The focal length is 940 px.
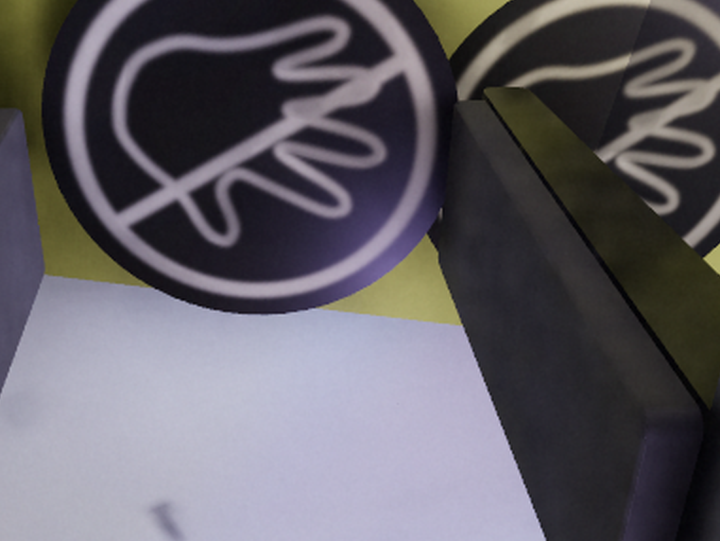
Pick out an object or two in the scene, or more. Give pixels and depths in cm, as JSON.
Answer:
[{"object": "round black hand sticker", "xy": [329, 142], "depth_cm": 8.9}]

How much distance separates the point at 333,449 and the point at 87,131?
0.06 metres

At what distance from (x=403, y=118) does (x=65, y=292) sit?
5.0 cm

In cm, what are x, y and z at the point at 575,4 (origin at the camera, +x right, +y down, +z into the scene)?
(2.1, -2.6, 9.5)

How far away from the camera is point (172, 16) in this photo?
3.26 inches

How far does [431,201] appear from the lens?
0.09m

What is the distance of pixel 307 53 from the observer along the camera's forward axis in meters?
0.09

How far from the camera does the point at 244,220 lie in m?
0.09

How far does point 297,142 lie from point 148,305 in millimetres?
37

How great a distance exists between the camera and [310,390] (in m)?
0.12

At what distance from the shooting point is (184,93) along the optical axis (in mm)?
87

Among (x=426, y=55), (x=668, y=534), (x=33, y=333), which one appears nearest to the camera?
(x=668, y=534)

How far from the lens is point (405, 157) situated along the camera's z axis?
0.09 metres

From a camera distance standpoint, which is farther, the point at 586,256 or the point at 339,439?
the point at 339,439

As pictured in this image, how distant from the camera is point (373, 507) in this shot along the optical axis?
0.448ft

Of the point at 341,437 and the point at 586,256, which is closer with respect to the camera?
the point at 586,256

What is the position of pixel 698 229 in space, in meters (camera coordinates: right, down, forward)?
(0.038, -0.005, 0.110)
